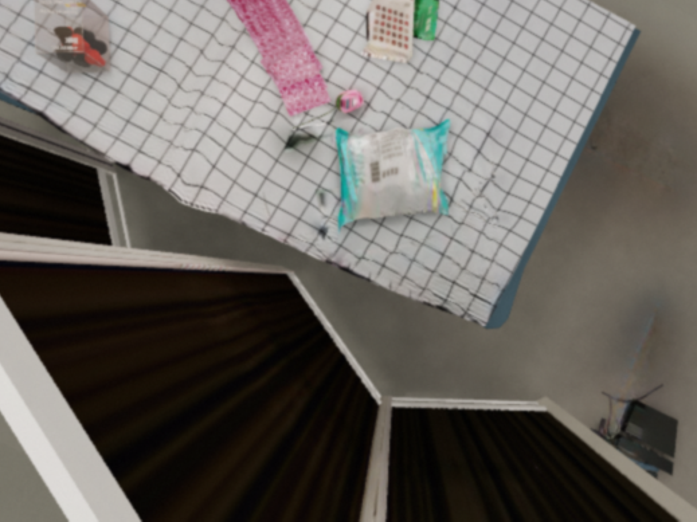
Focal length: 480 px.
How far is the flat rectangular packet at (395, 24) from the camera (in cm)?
97.0
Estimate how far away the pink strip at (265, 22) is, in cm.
96.0
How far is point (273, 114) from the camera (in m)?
0.950
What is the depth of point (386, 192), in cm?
92.6
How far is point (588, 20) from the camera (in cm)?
100.3
